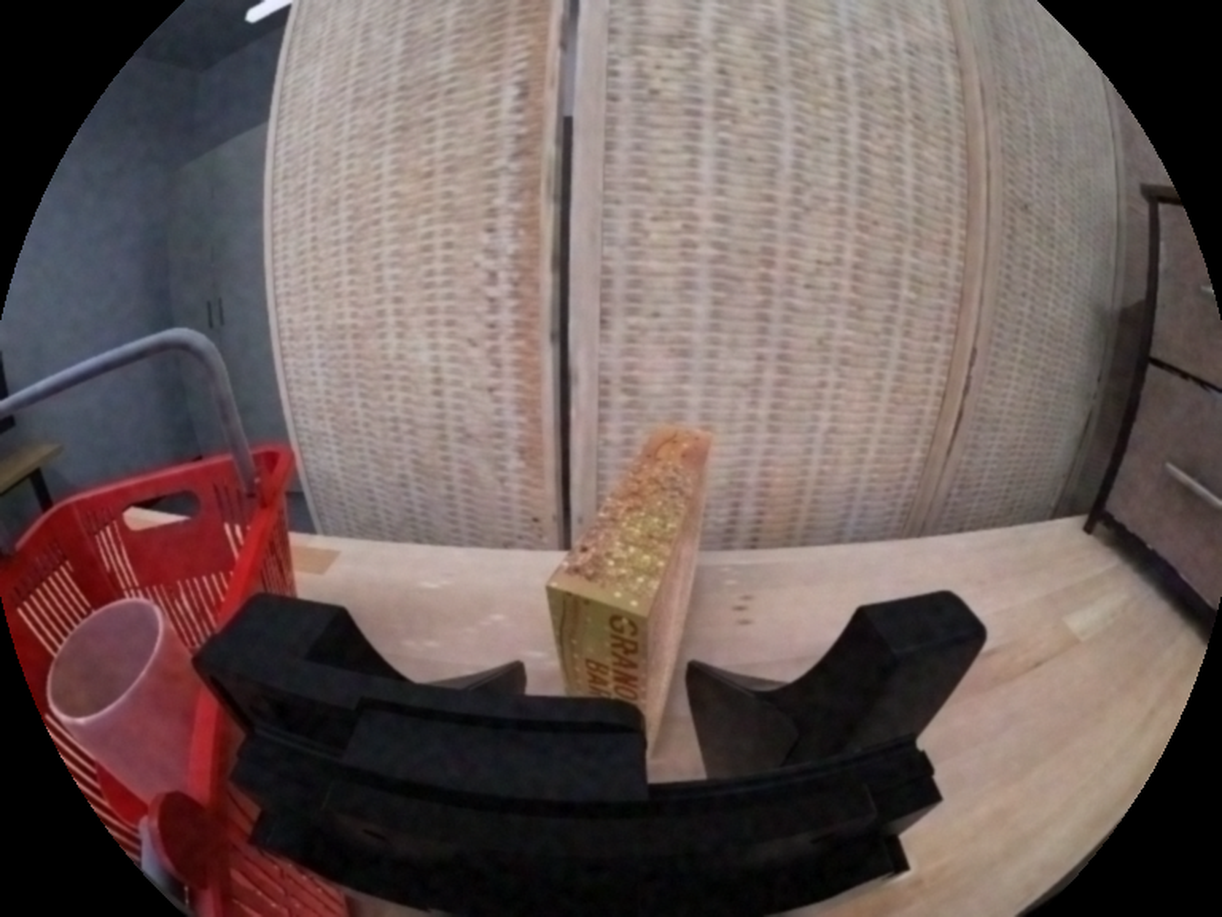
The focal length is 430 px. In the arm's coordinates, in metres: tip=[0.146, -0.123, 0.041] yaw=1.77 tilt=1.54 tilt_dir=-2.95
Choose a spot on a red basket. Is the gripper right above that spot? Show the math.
Red basket: at (194, 558)
Where the gripper would land: (603, 759)
Error right in the image ≈ -0.237 m
Error up in the image ≈ 0.024 m
Image right, in the arm's axes = (cos(yaw), sin(yaw)) = (cos(1.77), sin(1.77)) = (-0.198, 0.980)
Image up, in the arm's axes = (-sin(yaw), cos(yaw)) = (-0.980, -0.198)
Move = error right · image right + error up · image up = -0.237 · (-0.198, 0.980) + 0.024 · (-0.980, -0.198) = (0.023, -0.237) m
Target = tip + move = (0.146, -0.123) + (0.023, -0.237) = (0.169, -0.360) m
Length of the move = √(0.023² + (-0.237)²) = 0.238 m
Lined up (within 0.02 m)? 0.238 ≥ 0.02, so no
